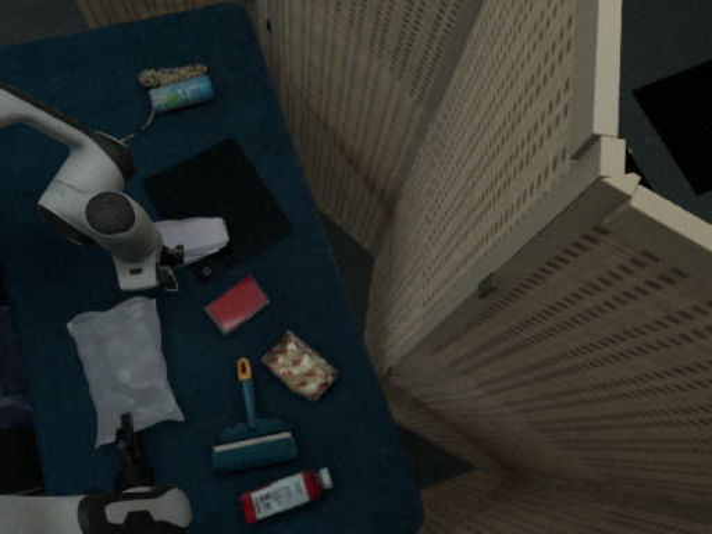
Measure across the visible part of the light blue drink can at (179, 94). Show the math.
Actual size ≈ 14.4 cm
Opposite edges: (151, 102), (211, 85)
Size in pixels = √((211 - 151)² + (102 - 85)²) = 62 px
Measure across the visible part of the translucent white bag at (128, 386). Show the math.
Actual size ≈ 26.2 cm
Opposite edges: (109, 310), (139, 430)
Size in pixels = √((139 - 109)² + (430 - 310)²) = 124 px
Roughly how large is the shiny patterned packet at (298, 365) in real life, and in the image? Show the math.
Actual size ≈ 14.9 cm
Opposite edges: (274, 344), (325, 389)
Size in pixels = √((325 - 274)² + (389 - 344)²) = 68 px
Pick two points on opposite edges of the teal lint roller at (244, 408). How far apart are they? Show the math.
Actual size ≈ 19.4 cm
Opposite edges: (237, 373), (256, 465)
Size in pixels = √((256 - 237)² + (465 - 373)²) = 94 px
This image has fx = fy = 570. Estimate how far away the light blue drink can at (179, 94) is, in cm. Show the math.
Depth = focal length · actual size / size in pixels = 570 · 14.4 / 62 = 132.4 cm
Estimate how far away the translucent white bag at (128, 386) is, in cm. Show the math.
Depth = focal length · actual size / size in pixels = 570 · 26.2 / 124 = 120.4 cm
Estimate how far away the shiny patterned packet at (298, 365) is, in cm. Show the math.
Depth = focal length · actual size / size in pixels = 570 · 14.9 / 68 = 124.9 cm
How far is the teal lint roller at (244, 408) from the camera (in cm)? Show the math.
Depth = focal length · actual size / size in pixels = 570 · 19.4 / 94 = 117.6 cm
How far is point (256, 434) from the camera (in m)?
1.187
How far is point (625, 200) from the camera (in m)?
0.346
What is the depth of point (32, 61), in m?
1.416
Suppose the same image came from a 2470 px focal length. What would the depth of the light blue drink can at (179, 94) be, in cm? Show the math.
Depth = focal length · actual size / size in pixels = 2470 · 14.4 / 62 = 573.7 cm
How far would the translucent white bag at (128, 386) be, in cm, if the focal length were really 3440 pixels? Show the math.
Depth = focal length · actual size / size in pixels = 3440 · 26.2 / 124 = 726.8 cm
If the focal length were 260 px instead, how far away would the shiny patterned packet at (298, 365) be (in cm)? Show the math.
Depth = focal length · actual size / size in pixels = 260 · 14.9 / 68 = 57.0 cm
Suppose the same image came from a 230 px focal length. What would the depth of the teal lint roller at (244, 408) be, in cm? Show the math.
Depth = focal length · actual size / size in pixels = 230 · 19.4 / 94 = 47.5 cm
